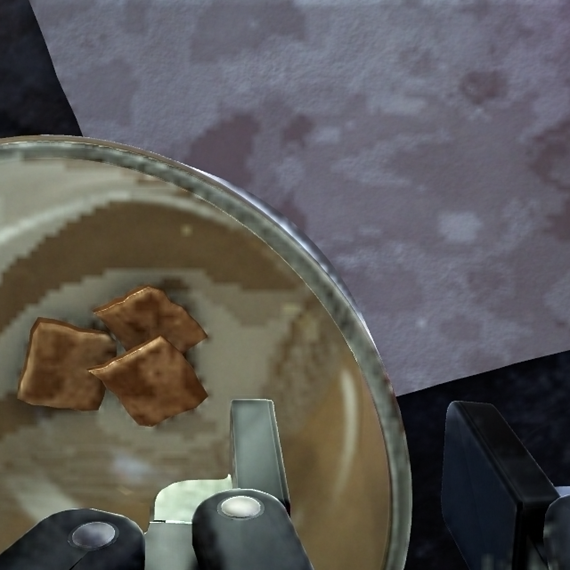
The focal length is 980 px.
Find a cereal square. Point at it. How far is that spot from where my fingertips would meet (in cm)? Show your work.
Where the fingertips would meet: at (359, 449), depth ≈ 17.0 cm
Cereal square: at (68, 387), depth ≈ 22.2 cm
Ahead = object depth − fingertip depth = 22.2 − 17.0 = 5.2 cm
Right of the fingertips ≈ -5.9 cm
Down from the fingertips ≈ -0.5 cm
Straight-line distance = √(ahead² + right² + down²) = √(5.2² + (-5.9)² + (-0.5)²) = 7.9 cm
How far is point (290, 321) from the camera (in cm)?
20.8
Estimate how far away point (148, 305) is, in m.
0.212
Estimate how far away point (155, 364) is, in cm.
21.4
